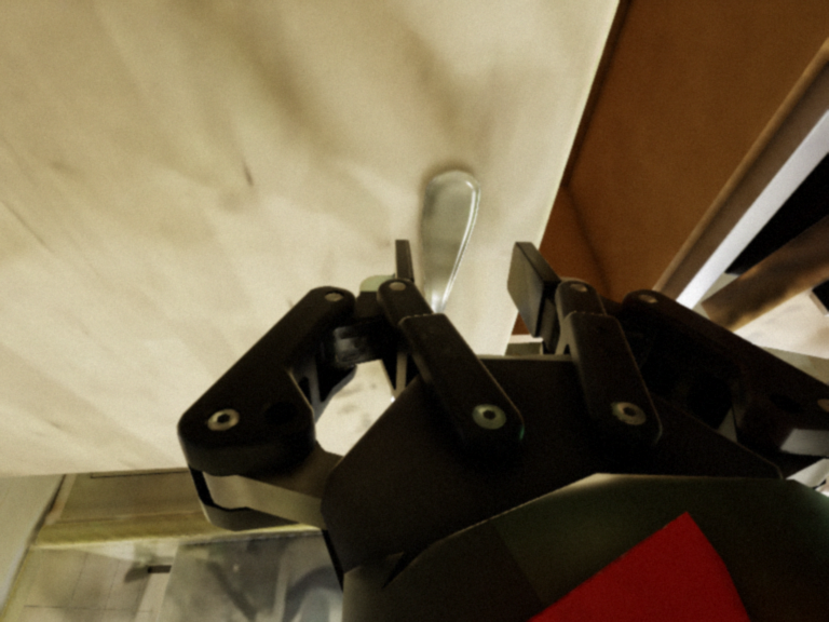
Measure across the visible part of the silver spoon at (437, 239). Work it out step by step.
Real size ≈ 2.0 cm
Edge pixels: (421, 236), (467, 245)
Apparent size = sqrt((467 - 421)^2 + (245 - 236)^2) = 47 px
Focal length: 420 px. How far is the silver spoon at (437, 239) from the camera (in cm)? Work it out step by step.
Depth = focal length * real size / apparent size = 420 * 2.0 / 47 = 17.9 cm
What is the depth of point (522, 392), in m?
0.090
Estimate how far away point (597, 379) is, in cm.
8.4
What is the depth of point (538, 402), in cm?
8.7
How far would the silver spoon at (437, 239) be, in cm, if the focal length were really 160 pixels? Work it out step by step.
Depth = focal length * real size / apparent size = 160 * 2.0 / 47 = 6.8 cm
